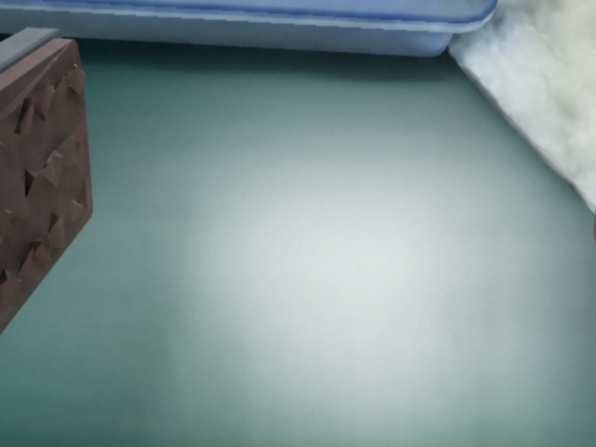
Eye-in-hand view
Depth comparison between point (x=233, y=187) and point (x=38, y=237): which is farther? Answer: point (x=233, y=187)
I'm checking: point (x=0, y=22) further than 420 mm from the camera? Write 1 for yes and 0 for no. Answer: 0
How far is point (x=387, y=157) from point (x=38, y=237)? I need it in millimeters. Answer: 111
What depth does the camera see point (x=387, y=157) at? I need it in millimeters. Answer: 188
